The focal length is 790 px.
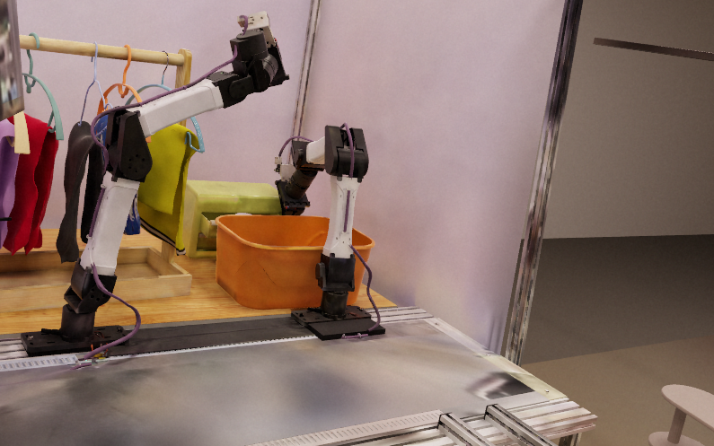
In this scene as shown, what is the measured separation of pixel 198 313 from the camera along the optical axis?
1.847 meters

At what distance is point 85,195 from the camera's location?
187.1 cm

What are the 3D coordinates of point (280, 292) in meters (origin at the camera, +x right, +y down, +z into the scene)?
(-0.187, 0.169, 1.939)

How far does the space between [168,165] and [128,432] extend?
0.702m

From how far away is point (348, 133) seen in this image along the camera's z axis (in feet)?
6.071

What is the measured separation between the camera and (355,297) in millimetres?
2075

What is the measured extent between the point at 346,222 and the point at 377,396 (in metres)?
0.460

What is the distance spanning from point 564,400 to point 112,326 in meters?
0.977

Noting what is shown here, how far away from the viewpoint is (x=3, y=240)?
5.288 ft

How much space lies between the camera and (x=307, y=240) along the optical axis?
2.233 metres

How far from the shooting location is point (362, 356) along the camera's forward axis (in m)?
1.760

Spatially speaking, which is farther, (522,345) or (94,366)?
(522,345)

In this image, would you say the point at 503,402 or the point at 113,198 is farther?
the point at 503,402

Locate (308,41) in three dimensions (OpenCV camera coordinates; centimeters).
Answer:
(-15.6, -58.5, 254.0)

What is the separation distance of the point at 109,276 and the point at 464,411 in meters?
0.750

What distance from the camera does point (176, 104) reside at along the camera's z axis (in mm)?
1534
